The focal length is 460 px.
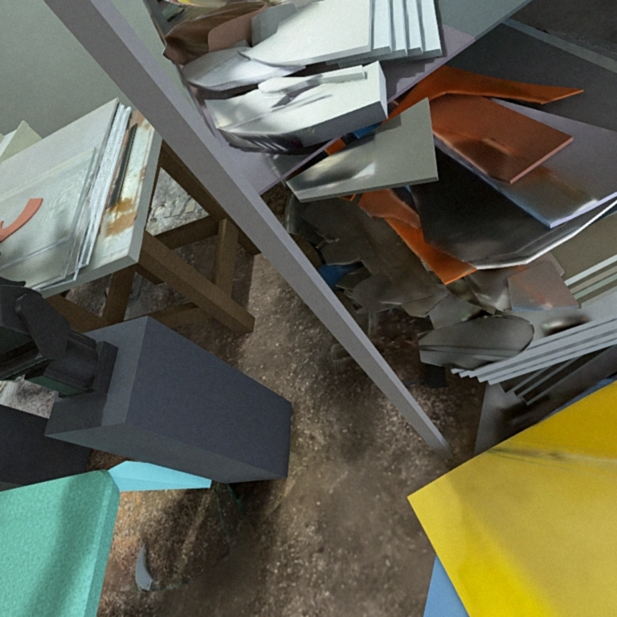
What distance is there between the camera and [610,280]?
0.56 meters

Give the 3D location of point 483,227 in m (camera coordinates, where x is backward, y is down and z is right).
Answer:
(-0.477, -0.084, 0.181)

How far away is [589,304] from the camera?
0.57m

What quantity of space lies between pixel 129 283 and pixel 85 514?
2.342 ft

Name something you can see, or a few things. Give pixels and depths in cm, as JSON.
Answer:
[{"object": "dark plate", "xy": [488, 231], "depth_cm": 47.1}]

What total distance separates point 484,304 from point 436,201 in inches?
5.79

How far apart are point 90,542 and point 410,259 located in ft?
1.88

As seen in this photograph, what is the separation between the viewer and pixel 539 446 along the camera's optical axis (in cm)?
57.7

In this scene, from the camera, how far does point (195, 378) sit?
2.135 ft

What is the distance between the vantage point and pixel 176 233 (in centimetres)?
114.1

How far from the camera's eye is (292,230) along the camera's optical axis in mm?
892

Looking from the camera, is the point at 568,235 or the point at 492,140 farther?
the point at 492,140

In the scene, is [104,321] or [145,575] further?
[104,321]

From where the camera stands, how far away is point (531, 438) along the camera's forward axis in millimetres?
586

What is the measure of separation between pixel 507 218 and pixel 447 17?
21.3cm

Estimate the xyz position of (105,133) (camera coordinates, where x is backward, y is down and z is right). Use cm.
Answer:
(-82.5, -31.4, -36.4)

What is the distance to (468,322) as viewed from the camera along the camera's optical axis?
0.62 meters

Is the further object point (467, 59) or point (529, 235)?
point (467, 59)
